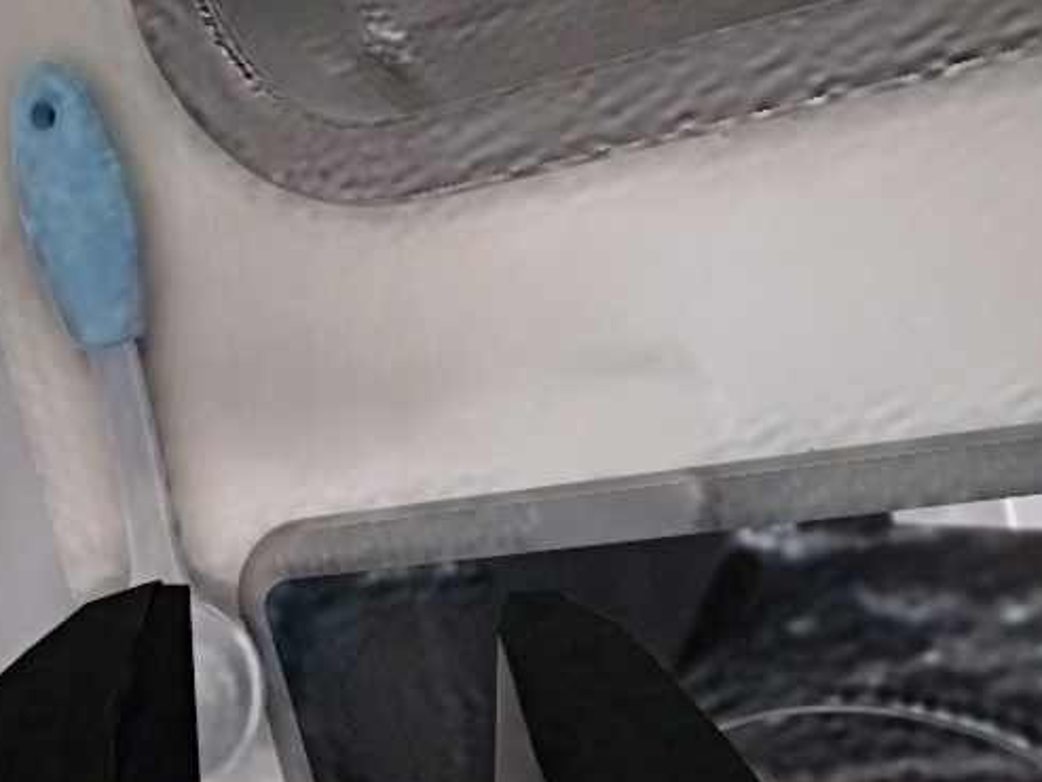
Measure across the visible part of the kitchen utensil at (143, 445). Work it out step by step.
Actual size ≈ 12.5 cm
Edge pixels: (36, 63), (233, 766)
Size in pixels = √((233 - 36)² + (766 - 63)²) = 730 px
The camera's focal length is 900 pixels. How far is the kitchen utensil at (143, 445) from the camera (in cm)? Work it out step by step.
Depth = focal length · actual size / size in pixels = 900 · 12.5 / 730 = 15.4 cm
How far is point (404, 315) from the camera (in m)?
0.147
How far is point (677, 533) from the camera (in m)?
0.136
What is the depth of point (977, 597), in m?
0.126
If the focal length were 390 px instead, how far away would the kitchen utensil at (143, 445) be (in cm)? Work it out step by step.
Depth = focal length · actual size / size in pixels = 390 · 12.5 / 730 = 6.7 cm
